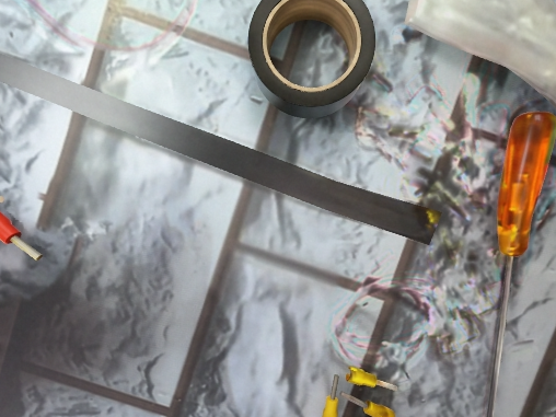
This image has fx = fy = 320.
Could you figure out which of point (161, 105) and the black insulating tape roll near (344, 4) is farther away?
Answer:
Point (161, 105), it's more distant.
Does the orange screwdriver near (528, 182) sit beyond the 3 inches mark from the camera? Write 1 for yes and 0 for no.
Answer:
1
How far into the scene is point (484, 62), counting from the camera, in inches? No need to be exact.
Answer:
It's about 6 inches away.
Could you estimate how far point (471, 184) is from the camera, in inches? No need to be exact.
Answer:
6 inches.
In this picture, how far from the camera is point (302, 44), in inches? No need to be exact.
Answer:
That's 6 inches.
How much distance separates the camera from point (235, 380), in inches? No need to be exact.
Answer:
About 7 inches from the camera.
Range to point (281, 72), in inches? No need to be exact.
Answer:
The depth is 7 inches.
